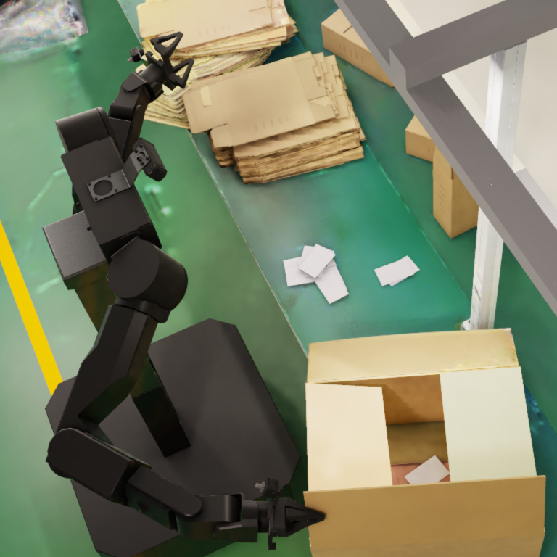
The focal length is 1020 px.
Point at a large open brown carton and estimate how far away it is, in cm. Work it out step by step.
Position in the image: (419, 400)
Edges: (307, 462), (532, 448)
Apparent size = sqrt((532 - 307)^2 + (462 - 448)^2) = 225 px
True size ≈ 44.1 cm
Distance from the camera = focal length * true size / apparent size = 1020 * 44.1 / 225 = 199.9 cm
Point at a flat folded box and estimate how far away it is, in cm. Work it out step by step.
Position in the image: (281, 30)
Edges: (185, 52), (286, 30)
Apparent size = sqrt((286 - 185)^2 + (52 - 30)^2) = 103 px
True size ≈ 28.8 cm
Distance from the camera = focal length * true size / apparent size = 1020 * 28.8 / 103 = 285.2 cm
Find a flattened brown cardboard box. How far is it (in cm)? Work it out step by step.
Position in the image: (249, 107)
Edges: (189, 124), (324, 87)
Apparent size = sqrt((324 - 189)^2 + (124 - 87)^2) = 140 px
True size ≈ 37.4 cm
Distance from the camera = focal length * true size / apparent size = 1020 * 37.4 / 140 = 272.5 cm
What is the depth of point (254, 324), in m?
3.32
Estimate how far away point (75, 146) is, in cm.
211.1
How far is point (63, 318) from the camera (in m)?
3.41
